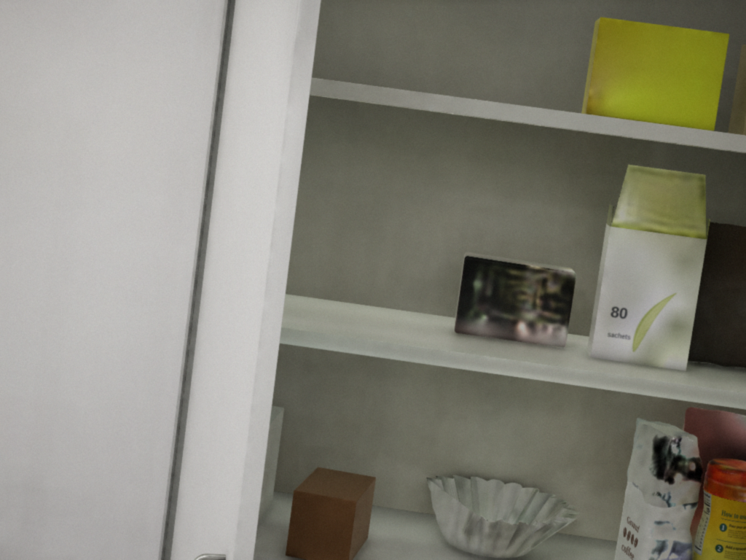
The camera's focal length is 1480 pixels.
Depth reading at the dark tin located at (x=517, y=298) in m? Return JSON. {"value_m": 1.83}
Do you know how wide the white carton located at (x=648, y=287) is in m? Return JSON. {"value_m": 0.12}
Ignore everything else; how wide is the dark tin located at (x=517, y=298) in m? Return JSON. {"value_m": 0.14}
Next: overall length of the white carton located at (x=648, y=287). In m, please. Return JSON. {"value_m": 0.24}
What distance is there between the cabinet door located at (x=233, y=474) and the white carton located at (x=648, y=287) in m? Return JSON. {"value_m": 0.64}
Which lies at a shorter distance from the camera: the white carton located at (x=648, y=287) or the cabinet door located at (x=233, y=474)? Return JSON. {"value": "cabinet door"}
